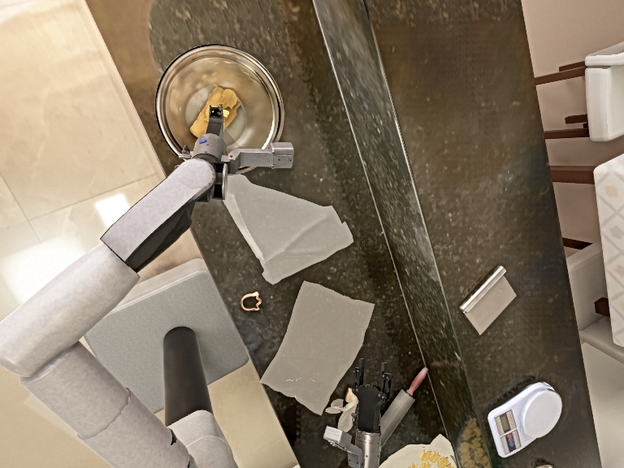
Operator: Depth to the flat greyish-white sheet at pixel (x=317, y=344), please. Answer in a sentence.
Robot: Its depth is about 113.5 cm.
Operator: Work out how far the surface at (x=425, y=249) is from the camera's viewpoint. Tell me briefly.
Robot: Maybe 98.1 cm.
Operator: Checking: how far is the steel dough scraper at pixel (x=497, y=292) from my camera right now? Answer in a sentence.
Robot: Its depth is about 104.5 cm.
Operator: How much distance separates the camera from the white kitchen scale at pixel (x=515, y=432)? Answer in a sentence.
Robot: I'd estimate 112.1 cm.
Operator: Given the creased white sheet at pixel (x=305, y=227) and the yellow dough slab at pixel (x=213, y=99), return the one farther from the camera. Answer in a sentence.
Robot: I think the creased white sheet.
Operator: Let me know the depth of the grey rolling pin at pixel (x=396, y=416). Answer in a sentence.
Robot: The grey rolling pin at pixel (x=396, y=416) sits about 121.9 cm away.
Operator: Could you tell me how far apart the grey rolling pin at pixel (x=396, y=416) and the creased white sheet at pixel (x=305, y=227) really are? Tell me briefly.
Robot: Roughly 65.1 cm.
